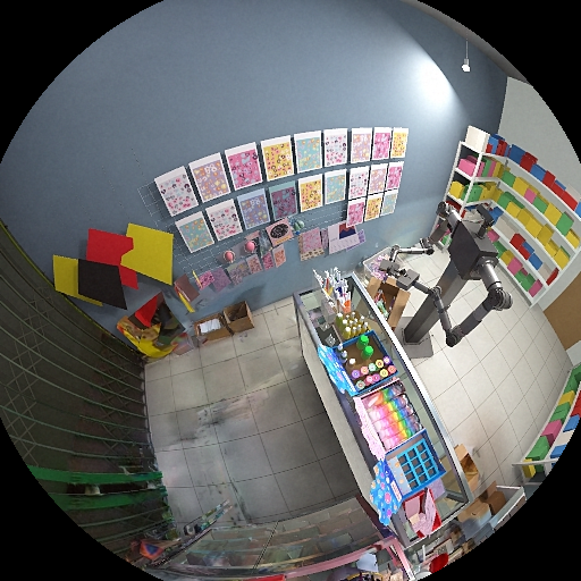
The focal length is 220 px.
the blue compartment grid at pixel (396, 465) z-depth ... 0.61 m
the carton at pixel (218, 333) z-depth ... 2.14 m
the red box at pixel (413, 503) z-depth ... 0.46 m
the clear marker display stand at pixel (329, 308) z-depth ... 0.96 m
